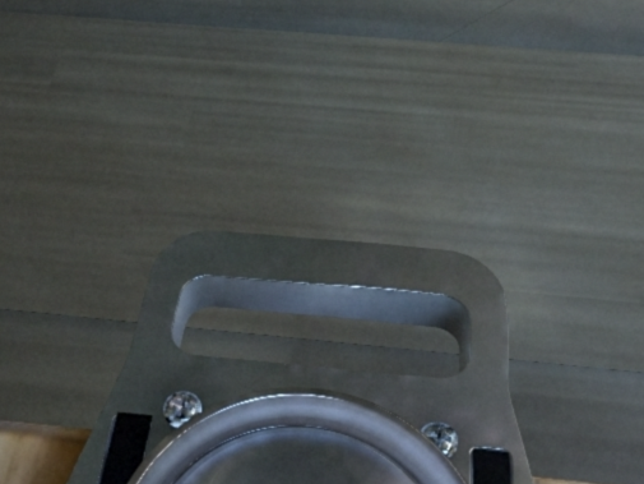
Question: Compared to pixel <492, 222>, how much farther from the lens is pixel <339, 44>? A rough figure will do. Tell me briefly.
Answer: Approximately 0.2 meters.

Question: Pixel <344, 22> or pixel <88, 323>, farther from camera? Tell me briefly.
Answer: Pixel <344, 22>, by depth.

Question: Pixel <346, 285> and pixel <636, 443>: how much farther off is the second one? A rough figure will do. Tell me briefly.
Answer: 0.8 meters more distance.

Question: How far away does pixel <316, 74> sit from the point where this was shot? A rough figure will do. Tell me briefly.
Answer: Roughly 1.5 meters.

Question: Give me the direct distance from pixel <492, 222> to pixel <344, 22>. A rough figure will do. Answer in a sentence.
Answer: My estimate is 0.5 meters.

Question: what is distance between pixel <636, 443> and pixel <316, 74>
A rough figure will do. Tell me briefly.
Answer: 0.7 meters

